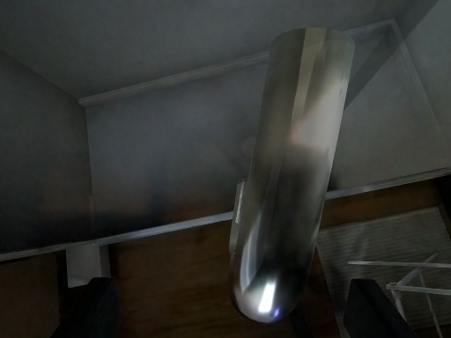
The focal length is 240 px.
Relative to the gripper, how far over to the left or right is point (239, 184)? (in metres)
Answer:
right by 0.011
Find the distance between point (239, 184) and the camera. (in metres) Just the number.
Answer:
0.242
